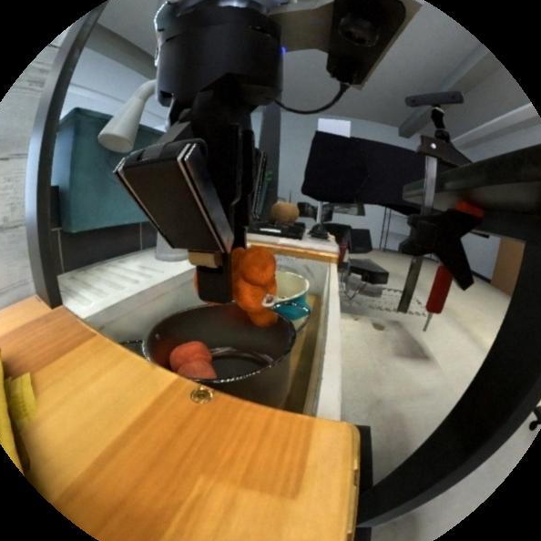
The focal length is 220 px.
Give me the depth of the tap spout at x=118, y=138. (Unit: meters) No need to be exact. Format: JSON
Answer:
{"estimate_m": 0.13}
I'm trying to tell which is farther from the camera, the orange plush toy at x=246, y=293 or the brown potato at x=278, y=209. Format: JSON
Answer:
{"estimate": "brown potato"}
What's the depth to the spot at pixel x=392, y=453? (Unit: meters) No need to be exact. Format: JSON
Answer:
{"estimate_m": 0.45}
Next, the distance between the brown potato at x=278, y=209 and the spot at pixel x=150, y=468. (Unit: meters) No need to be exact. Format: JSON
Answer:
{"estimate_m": 0.58}
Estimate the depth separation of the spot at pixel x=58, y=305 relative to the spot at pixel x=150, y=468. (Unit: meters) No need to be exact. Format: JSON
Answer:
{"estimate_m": 0.07}
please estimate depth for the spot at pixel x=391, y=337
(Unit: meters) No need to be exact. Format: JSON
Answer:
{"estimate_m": 1.16}
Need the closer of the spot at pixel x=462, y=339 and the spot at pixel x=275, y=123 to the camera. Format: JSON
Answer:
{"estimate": "spot at pixel x=275, y=123"}
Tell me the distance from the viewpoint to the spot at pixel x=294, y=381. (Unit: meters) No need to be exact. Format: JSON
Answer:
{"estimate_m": 0.19}
